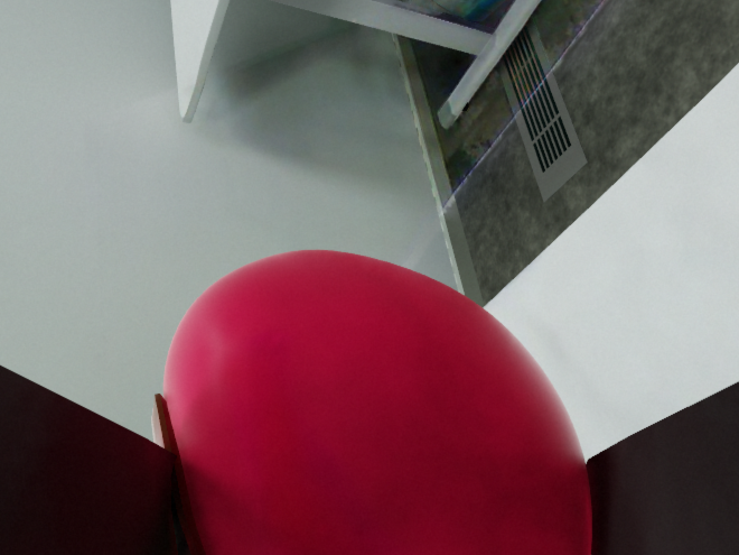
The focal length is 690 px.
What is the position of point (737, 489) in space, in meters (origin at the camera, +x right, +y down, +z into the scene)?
(0.032, 0.019, 0.059)

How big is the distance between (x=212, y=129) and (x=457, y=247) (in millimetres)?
662

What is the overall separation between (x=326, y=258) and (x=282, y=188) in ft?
5.066

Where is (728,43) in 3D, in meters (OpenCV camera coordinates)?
(0.591, -0.385, 1.127)

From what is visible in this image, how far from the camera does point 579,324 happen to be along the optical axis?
0.377 meters

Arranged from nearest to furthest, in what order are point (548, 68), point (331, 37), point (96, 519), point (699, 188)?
point (96, 519) < point (699, 188) < point (548, 68) < point (331, 37)

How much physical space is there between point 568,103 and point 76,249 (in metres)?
1.042

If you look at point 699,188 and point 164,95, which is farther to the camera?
point 164,95

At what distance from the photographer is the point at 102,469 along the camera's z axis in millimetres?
73

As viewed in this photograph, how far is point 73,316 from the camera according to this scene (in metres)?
1.273

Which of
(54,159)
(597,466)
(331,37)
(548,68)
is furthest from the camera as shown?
(331,37)

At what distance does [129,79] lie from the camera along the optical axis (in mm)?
1592

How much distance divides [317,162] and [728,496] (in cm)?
168.5

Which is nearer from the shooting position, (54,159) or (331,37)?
(54,159)

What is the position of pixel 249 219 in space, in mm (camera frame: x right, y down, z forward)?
(-267, -129, 1542)

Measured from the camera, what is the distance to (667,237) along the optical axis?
32.7 centimetres

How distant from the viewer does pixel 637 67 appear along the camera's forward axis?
1298 mm

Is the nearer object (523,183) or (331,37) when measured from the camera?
(523,183)

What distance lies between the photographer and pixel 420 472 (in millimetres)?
79

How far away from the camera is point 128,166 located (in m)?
1.478

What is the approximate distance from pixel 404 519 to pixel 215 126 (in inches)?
64.59

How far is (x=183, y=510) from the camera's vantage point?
9.2cm

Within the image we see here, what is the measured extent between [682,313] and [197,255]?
48.59 inches
